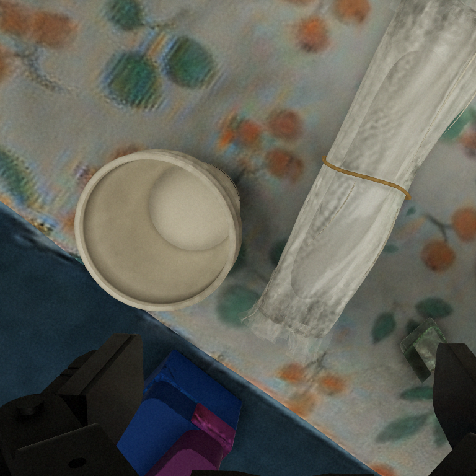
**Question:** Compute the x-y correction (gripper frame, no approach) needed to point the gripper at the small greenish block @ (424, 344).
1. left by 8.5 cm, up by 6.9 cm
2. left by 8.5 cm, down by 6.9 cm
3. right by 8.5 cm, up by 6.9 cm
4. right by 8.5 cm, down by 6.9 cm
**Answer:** 4

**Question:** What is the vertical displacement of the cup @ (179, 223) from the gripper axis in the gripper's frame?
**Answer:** Up by 1.4 cm

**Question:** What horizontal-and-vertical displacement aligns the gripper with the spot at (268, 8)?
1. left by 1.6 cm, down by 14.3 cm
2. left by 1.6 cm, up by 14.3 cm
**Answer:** 2

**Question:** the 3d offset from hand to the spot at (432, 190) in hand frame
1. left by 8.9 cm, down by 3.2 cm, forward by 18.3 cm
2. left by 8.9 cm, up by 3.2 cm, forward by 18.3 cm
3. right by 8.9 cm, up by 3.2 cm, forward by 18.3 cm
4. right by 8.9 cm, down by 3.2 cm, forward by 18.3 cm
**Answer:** 3

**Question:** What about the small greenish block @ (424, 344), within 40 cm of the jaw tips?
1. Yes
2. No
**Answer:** 1

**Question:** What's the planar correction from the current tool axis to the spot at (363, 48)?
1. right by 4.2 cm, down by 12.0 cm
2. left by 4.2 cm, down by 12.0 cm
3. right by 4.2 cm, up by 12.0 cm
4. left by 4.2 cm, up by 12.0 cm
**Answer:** 3

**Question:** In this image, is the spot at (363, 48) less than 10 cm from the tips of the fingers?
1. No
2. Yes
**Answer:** 1

